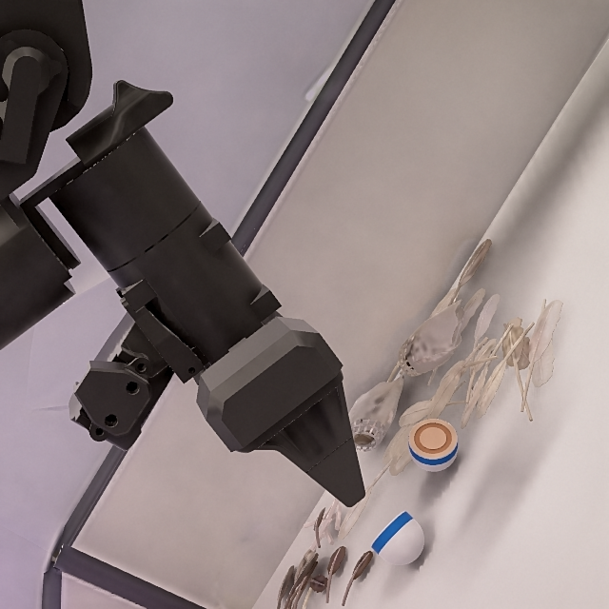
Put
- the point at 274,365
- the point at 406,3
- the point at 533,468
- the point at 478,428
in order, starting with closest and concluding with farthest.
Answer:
the point at 274,365
the point at 533,468
the point at 478,428
the point at 406,3

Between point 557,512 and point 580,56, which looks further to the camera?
point 580,56

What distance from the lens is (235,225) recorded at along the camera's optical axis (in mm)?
748

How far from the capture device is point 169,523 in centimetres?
78.2

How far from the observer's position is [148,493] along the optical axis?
775mm

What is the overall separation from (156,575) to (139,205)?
32.4 centimetres

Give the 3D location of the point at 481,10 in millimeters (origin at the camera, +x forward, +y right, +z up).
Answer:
(737, 108, 179)

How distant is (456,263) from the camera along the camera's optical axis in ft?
2.531

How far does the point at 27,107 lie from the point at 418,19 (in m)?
0.295

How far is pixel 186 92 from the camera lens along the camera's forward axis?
717 mm

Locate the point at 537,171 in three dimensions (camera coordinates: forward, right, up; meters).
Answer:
(0.746, 0.144, 0.082)

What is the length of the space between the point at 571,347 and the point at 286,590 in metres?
0.271

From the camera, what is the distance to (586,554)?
516 millimetres

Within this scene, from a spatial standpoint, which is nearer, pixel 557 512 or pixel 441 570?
pixel 557 512

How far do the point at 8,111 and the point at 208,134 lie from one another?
219 mm

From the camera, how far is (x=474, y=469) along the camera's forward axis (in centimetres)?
63.6

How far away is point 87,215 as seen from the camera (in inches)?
21.97
